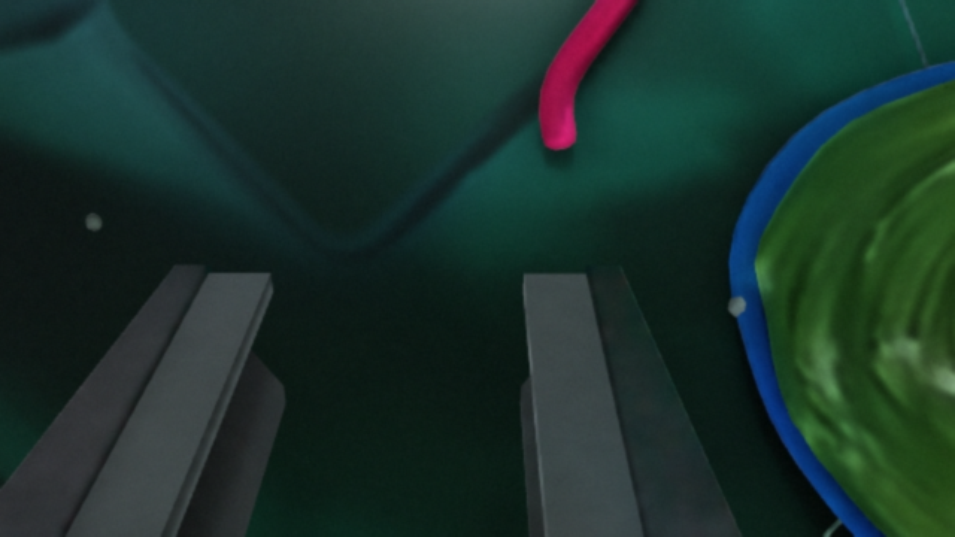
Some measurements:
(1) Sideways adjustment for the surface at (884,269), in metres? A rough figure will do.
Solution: Right 0.09 m
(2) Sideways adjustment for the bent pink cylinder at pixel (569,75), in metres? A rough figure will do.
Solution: Right 0.03 m
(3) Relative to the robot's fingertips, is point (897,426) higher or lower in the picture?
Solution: Lower
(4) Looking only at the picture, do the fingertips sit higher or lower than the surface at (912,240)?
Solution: Lower
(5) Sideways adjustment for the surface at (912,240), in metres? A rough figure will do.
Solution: Right 0.09 m
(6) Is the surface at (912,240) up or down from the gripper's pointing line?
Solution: Down
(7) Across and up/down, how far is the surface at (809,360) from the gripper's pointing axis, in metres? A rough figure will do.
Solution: Right 0.08 m and down 0.04 m
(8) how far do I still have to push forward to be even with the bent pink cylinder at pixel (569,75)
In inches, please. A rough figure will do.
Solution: 4 in
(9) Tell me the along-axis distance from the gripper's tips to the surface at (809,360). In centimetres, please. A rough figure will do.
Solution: 6 cm
